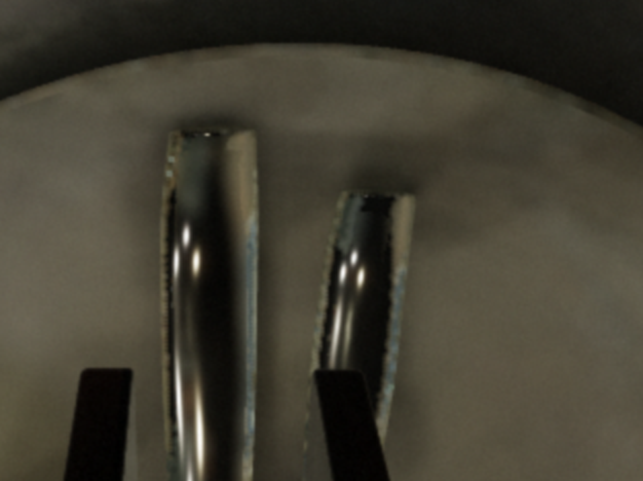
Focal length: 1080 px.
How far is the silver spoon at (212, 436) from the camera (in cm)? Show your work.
True size ~ 1.6 cm
Edge pixels: (164, 436), (254, 436)
Apparent size = 254 - 164 = 90 px
Depth = focal length * true size / apparent size = 1080 * 1.6 / 90 = 19.2 cm
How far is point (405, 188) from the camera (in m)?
0.18
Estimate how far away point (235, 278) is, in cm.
18.2
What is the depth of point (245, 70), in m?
0.15
